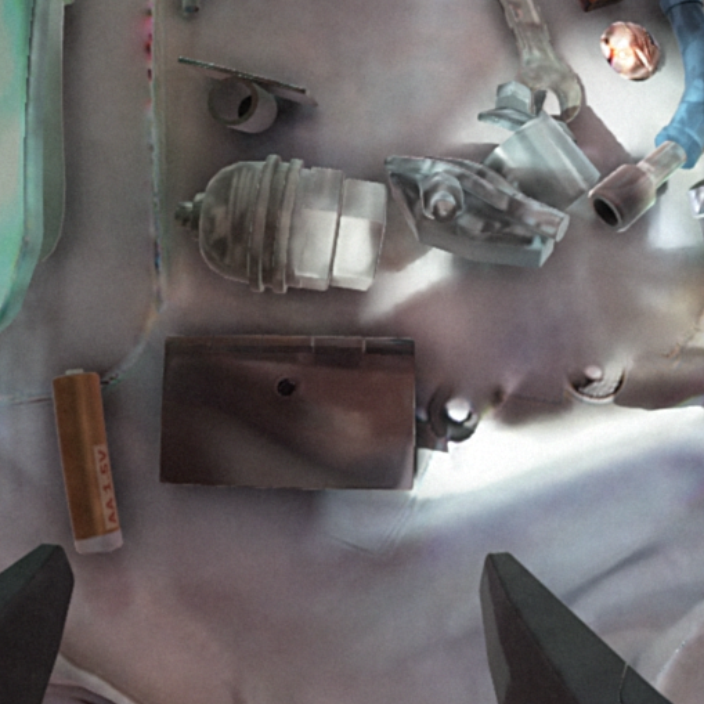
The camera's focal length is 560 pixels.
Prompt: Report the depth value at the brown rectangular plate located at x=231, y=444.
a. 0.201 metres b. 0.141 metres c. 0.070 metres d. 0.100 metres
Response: b

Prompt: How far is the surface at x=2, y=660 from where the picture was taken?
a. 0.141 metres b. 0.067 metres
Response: b

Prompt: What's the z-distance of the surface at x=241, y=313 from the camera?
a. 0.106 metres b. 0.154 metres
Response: b

